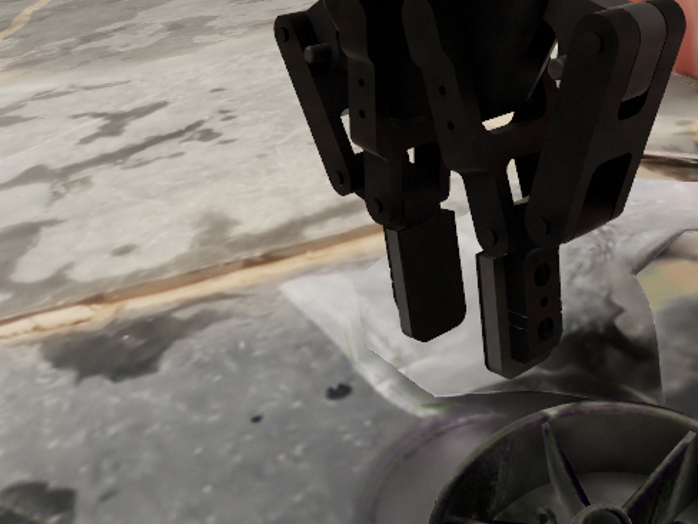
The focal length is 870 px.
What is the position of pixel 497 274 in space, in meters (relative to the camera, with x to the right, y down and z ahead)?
(0.039, 0.003, 0.229)

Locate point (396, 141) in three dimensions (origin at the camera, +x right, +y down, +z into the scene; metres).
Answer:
(0.014, -0.034, 0.245)

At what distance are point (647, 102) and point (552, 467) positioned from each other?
14.1 cm

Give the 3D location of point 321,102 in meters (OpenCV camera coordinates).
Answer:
(-0.008, -0.049, 0.265)

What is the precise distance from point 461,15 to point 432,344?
19.3 centimetres

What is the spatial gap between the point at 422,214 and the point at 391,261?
0.057ft

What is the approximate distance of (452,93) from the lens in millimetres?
209

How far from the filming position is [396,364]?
374 mm

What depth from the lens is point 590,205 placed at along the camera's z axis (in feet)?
0.679

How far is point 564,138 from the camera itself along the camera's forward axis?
19.1cm

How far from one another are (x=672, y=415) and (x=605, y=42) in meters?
0.145

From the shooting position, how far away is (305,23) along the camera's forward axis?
26.6cm

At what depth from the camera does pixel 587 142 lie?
0.186 meters

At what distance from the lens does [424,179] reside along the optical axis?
26.2cm

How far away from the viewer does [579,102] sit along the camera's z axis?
0.184 meters

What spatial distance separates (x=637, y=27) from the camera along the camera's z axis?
174 mm

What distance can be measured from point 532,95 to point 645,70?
0.046 m

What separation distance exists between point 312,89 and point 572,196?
0.102 m
